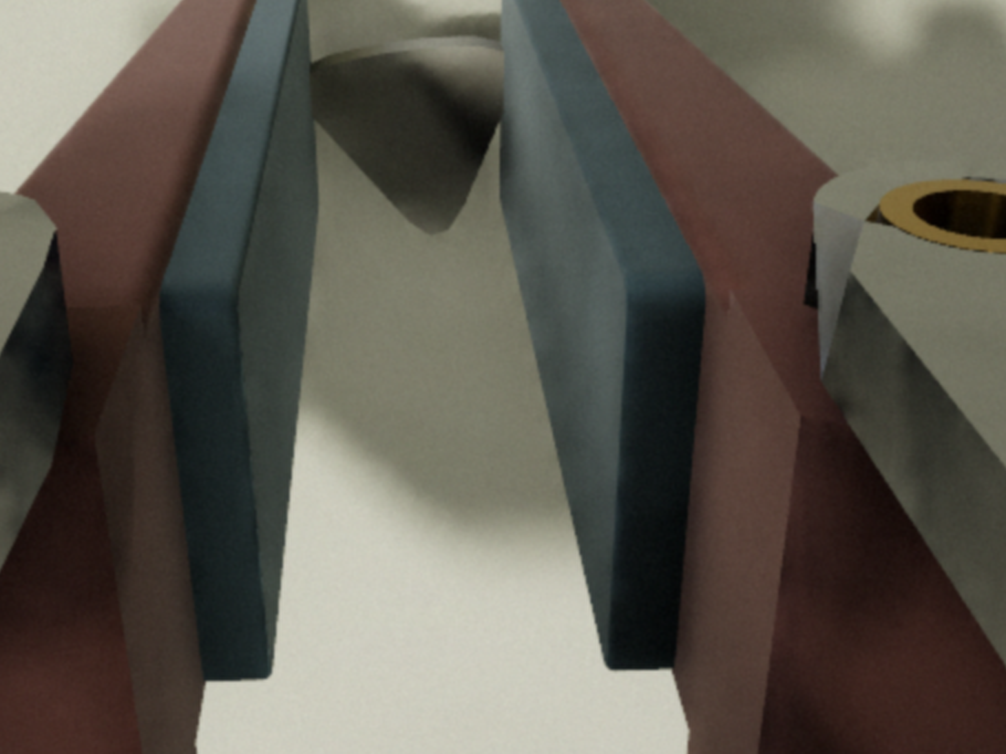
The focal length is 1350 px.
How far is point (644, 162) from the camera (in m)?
0.063
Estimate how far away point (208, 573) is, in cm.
5.7
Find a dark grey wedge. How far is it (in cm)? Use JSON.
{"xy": [412, 116], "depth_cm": 10.6}
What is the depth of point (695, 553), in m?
0.055
